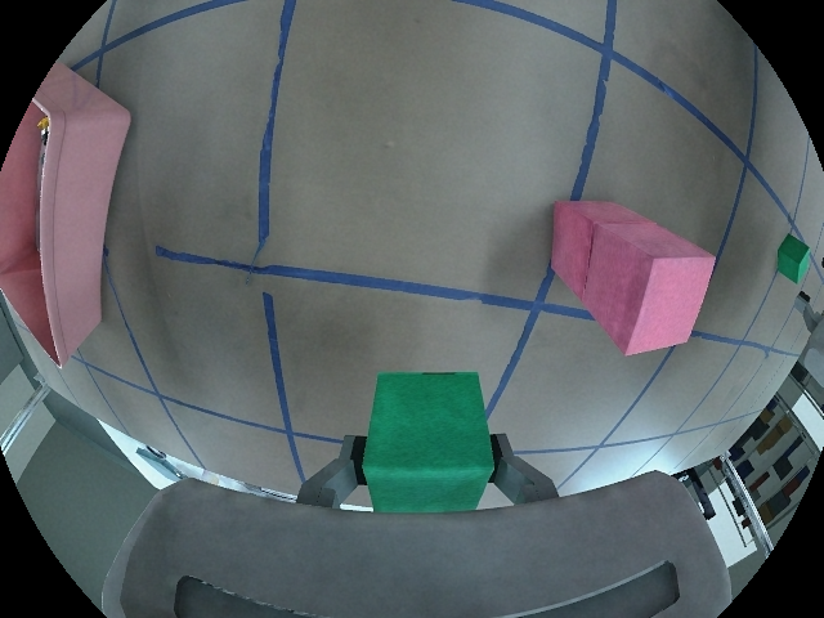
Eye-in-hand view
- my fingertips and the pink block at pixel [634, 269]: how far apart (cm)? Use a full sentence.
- The straight-line distance between the gripper tips and the pink block at pixel [634, 269] is 14 centimetres.
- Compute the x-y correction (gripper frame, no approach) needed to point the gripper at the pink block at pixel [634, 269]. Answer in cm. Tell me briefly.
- Move the gripper 11 centimetres right and 8 centimetres up.
